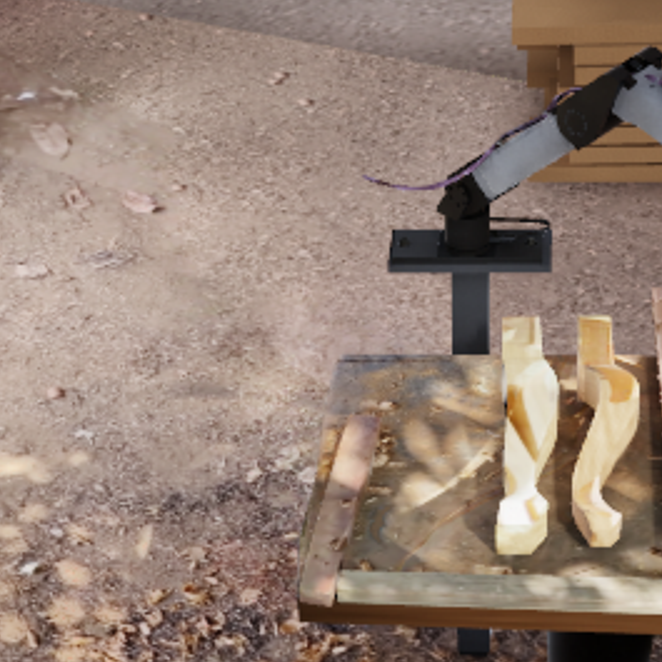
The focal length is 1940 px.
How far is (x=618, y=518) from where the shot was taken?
222.9cm

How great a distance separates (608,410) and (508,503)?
0.682ft

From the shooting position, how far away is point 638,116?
238.9 cm

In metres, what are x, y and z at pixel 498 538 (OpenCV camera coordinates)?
(0.192, 0.238, 2.235)

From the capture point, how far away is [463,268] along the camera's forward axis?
2.73 m

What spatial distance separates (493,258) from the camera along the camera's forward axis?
272.2 centimetres

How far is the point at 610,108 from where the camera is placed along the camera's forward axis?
2.40 meters

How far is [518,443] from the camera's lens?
2.33m

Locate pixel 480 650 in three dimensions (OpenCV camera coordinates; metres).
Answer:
(0.246, 0.524, 3.173)

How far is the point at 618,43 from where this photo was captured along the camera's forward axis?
4.21m

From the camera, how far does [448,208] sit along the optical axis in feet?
8.82

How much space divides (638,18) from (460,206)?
1.67 metres

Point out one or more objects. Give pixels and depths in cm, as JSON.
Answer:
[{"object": "curved wooden furniture leg", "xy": [595, 360], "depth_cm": 245.2}, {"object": "large leg blank", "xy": [518, 388], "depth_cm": 238.9}]

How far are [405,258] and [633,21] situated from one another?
5.377 ft
